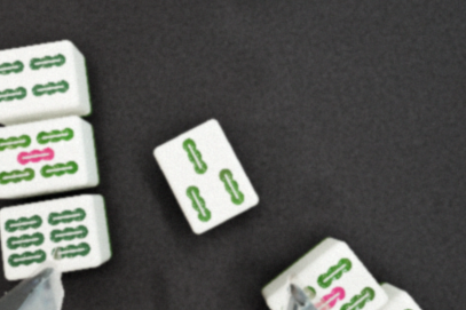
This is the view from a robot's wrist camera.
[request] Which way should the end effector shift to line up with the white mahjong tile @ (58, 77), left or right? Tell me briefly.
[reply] I'd say left.
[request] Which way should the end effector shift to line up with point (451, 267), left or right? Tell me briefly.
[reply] I'd say right.
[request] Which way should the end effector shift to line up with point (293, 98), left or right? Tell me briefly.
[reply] I'd say right.
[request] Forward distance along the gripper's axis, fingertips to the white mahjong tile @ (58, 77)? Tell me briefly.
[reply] Roughly 9 centimetres.
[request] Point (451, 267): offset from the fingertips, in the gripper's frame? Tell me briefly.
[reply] It's 13 centimetres right, 5 centimetres down and 6 centimetres forward.
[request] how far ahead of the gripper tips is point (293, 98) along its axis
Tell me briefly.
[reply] Around 11 centimetres forward.
